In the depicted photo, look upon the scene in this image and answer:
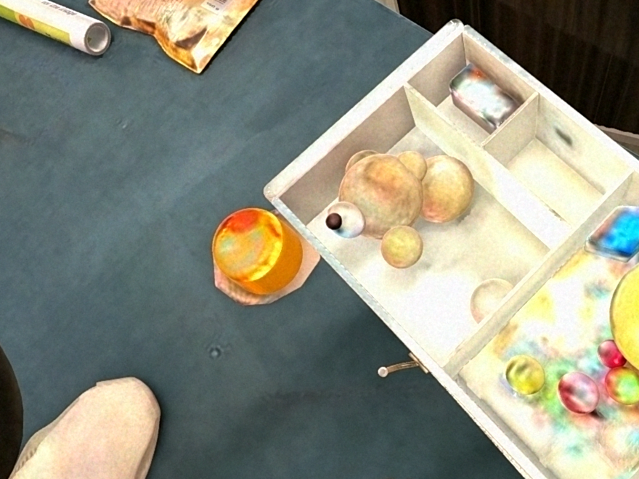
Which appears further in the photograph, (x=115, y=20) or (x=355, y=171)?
(x=115, y=20)

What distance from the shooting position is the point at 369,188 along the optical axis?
29.2 centimetres

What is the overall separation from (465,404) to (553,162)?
13.9 cm

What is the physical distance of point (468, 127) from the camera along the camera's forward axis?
33.6cm

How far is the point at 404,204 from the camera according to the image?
0.29 m

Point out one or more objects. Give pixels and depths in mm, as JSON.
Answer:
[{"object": "orange jelly", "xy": [274, 256], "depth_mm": 531}, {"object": "small blue block", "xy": [624, 239], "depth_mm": 262}, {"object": "brown toy bear", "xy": [441, 191], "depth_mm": 301}, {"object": "small green ball", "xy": [624, 391], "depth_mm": 249}, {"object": "small yellow ball", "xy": [532, 377], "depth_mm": 260}]

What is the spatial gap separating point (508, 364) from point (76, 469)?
0.40m

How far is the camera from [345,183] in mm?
303

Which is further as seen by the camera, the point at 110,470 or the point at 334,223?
the point at 110,470

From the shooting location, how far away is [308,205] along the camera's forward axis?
0.33 metres

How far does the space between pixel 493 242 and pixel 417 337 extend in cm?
6.0

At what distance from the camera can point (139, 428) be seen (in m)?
0.52

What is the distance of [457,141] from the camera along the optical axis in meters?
0.30

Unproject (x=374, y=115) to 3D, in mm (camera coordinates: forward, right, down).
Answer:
(310, 27, -60)

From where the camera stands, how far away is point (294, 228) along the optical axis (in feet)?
1.89

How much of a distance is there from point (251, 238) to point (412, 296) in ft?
0.81

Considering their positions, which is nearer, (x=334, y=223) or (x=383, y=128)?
(x=334, y=223)

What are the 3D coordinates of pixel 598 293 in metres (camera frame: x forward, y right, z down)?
(0.273, 0.123, 0.024)
